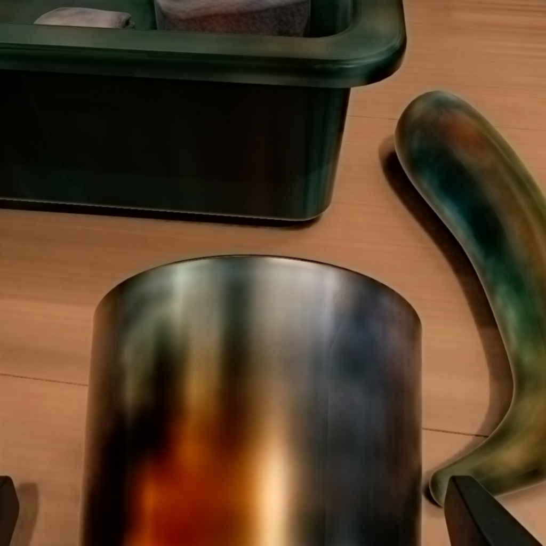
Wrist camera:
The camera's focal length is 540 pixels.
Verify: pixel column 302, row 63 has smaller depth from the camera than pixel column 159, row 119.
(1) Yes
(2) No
1
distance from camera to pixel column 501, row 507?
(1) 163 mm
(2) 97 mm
2
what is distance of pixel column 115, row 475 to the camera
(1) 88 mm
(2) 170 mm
1
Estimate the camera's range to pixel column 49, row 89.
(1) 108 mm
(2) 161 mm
2
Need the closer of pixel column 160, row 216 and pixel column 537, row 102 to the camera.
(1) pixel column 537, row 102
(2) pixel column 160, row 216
2
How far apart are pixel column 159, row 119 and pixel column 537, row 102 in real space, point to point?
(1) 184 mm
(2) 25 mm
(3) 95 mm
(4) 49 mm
1
